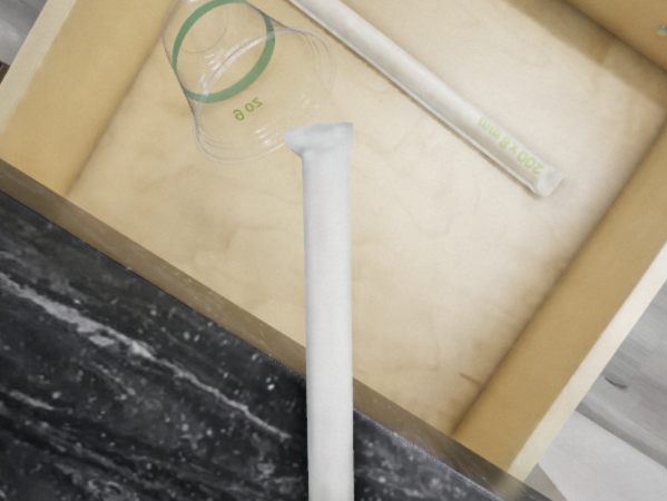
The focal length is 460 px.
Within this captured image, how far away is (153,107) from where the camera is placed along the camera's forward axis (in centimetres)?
32.2

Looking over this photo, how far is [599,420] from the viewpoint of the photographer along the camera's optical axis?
3.396 ft

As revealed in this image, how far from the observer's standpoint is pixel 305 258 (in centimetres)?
16.3

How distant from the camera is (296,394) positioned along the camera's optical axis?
17.3cm

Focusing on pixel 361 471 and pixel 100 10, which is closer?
pixel 361 471

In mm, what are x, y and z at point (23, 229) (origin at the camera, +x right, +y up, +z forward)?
(-115, 7, 174)

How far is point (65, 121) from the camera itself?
0.28m

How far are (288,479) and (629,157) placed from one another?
11.95 inches

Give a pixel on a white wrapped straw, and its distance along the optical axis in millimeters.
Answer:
(319, 141), 163 millimeters

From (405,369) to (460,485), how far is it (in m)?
0.15

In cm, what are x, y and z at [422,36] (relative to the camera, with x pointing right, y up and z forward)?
(6.1, 14.5, 31.3)

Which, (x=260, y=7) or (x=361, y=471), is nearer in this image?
(x=361, y=471)

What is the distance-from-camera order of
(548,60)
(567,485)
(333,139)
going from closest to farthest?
(333,139), (567,485), (548,60)

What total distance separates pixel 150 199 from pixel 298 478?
0.23 meters

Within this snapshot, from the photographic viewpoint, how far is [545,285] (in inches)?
12.56

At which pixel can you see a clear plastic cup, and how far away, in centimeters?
(204,45), 24.2 centimeters

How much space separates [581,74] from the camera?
31.1 centimetres

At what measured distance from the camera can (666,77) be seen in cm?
30.9
